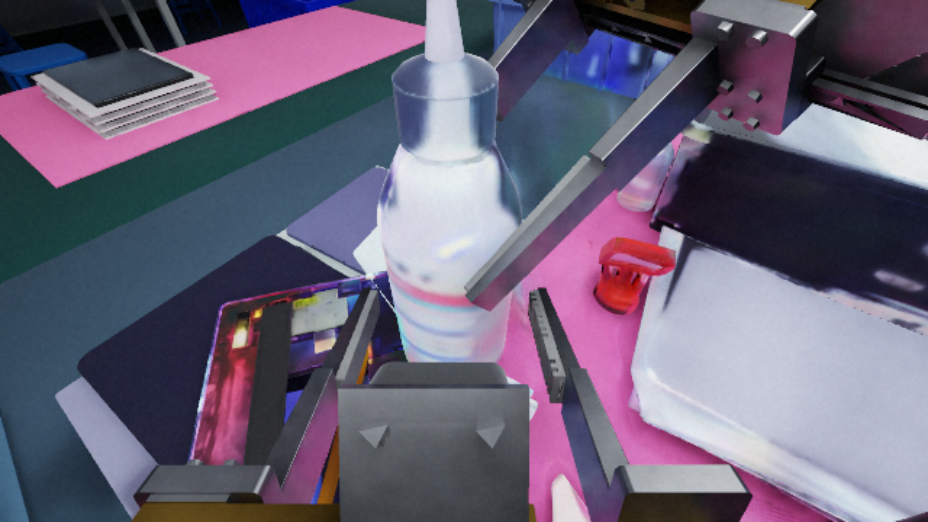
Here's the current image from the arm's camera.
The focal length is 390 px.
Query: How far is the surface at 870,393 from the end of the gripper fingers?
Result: About 36.3 cm
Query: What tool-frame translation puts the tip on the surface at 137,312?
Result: Left: 33.3 cm; down: 13.7 cm; forward: 18.9 cm
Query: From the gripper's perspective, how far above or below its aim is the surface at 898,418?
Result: Down: 14.5 cm
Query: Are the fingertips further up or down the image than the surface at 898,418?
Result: Up
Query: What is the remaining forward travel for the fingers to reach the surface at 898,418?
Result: About 6.2 cm
